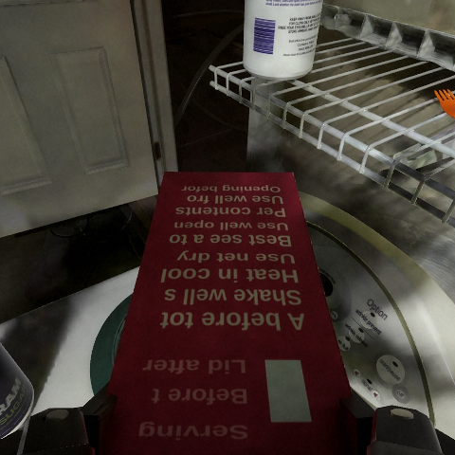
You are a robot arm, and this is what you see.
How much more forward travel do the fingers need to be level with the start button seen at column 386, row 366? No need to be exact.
The start button seen at column 386, row 366: 11 in.
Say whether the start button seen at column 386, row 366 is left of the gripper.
No.
